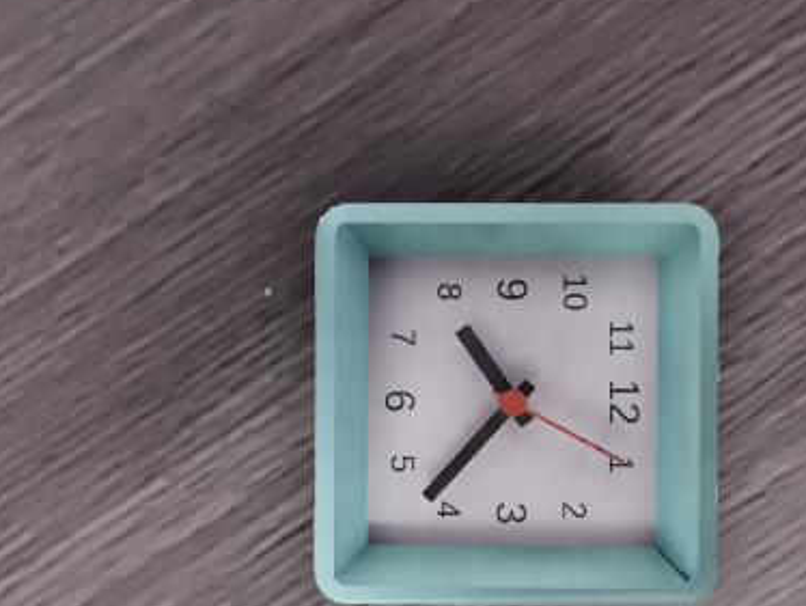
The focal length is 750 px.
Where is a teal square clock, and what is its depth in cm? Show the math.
Position in the image: (574, 481)
Opposite edges: (314, 405), (717, 405)
Span in the image = 717 − 314 = 403 px
Physical span ≈ 5.9 cm
Distance = focal length × physical span / span in the image = 750 × 5.9 / 403 = 11.0 cm
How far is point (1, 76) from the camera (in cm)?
14.4
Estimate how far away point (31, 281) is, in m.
0.143
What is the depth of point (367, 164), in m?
0.142
